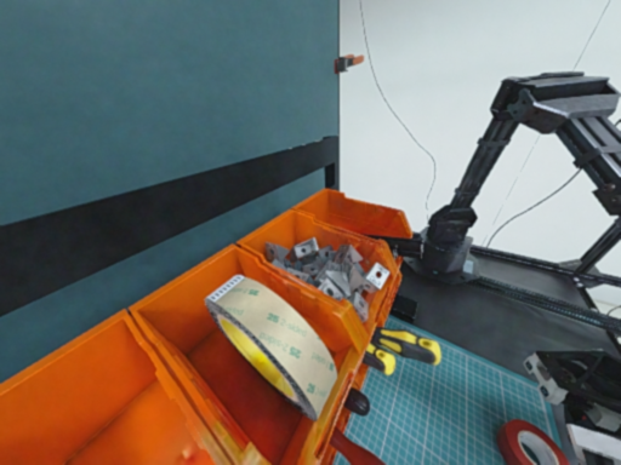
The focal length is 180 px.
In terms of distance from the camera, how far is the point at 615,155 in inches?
8.14

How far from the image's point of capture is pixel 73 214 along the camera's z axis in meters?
0.114

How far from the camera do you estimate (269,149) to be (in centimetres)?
44.2

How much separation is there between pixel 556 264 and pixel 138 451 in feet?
3.034

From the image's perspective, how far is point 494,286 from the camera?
0.475 meters

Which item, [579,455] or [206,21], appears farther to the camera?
[206,21]

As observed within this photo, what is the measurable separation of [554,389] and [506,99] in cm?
40.4

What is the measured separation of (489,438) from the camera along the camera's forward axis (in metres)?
0.274

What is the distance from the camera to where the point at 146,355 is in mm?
165

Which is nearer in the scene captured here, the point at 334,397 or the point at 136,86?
the point at 334,397

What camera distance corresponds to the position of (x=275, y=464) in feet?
0.436

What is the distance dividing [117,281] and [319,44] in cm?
69.7

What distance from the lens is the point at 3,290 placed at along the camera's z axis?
3.98 inches

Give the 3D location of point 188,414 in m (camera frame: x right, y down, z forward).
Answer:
(-0.069, 0.103, 0.103)

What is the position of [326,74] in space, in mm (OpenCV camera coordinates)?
(49, -476, 546)

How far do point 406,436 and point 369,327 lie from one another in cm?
26.5

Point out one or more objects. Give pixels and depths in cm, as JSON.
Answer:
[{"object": "beige tape roll", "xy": [289, 352], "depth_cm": 10.1}, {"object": "orange bin", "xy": [292, 233], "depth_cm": 29.9}, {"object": "metal corner bracket", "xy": [280, 252], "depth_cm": 24.7}, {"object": "long black bar", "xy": [130, 218], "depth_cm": 13.7}]

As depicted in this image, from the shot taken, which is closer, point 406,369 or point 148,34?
point 148,34
